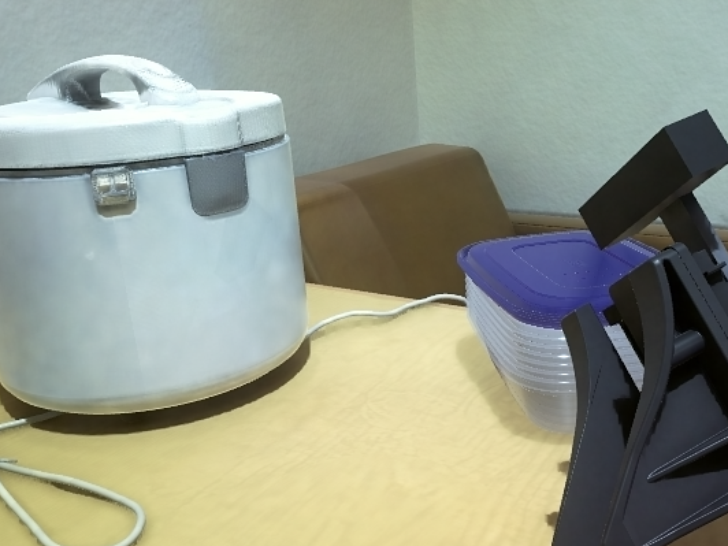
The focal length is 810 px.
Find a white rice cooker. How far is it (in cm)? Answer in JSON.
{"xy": [82, 320], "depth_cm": 58.0}
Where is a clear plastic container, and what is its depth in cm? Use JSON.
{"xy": [512, 326], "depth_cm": 55.7}
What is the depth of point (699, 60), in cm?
139.5
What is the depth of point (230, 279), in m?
0.615
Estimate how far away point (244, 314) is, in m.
0.630
